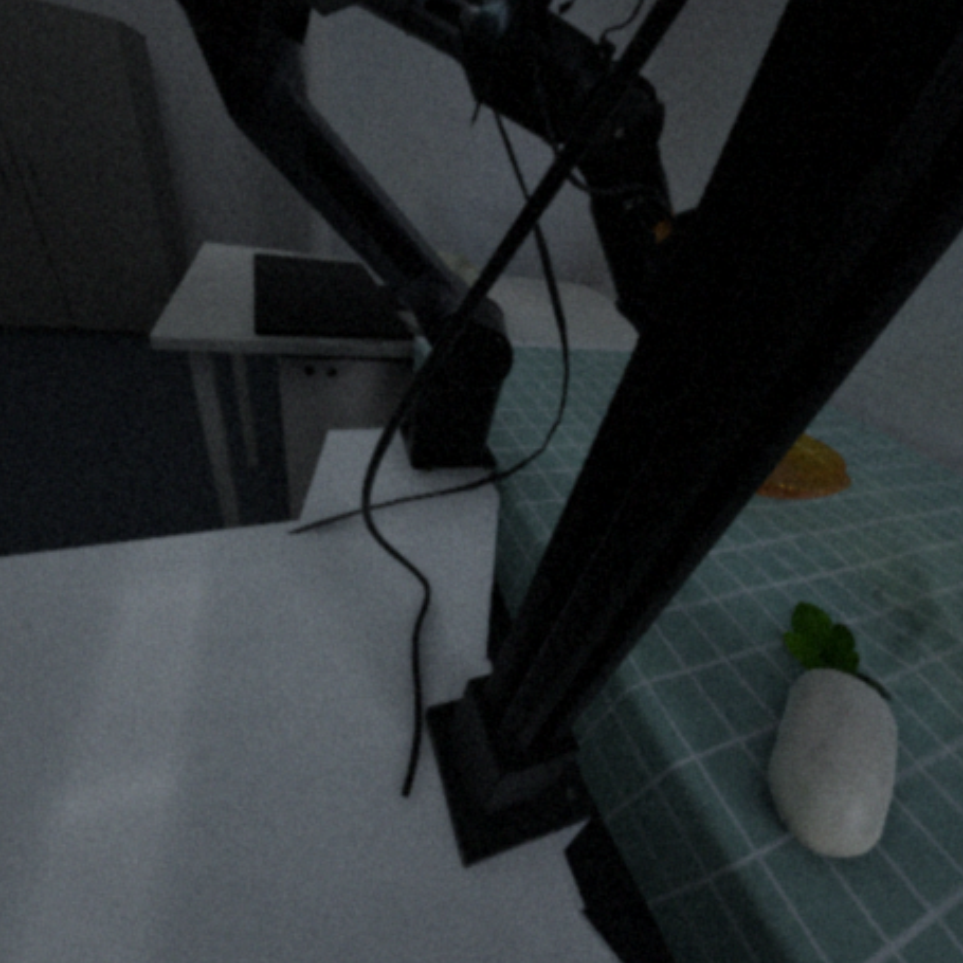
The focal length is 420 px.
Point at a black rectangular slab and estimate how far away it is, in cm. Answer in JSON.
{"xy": [318, 307], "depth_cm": 83.6}
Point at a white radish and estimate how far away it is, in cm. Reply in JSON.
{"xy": [811, 794], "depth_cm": 22.4}
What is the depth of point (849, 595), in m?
0.406
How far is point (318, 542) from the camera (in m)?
0.350
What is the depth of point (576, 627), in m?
0.130
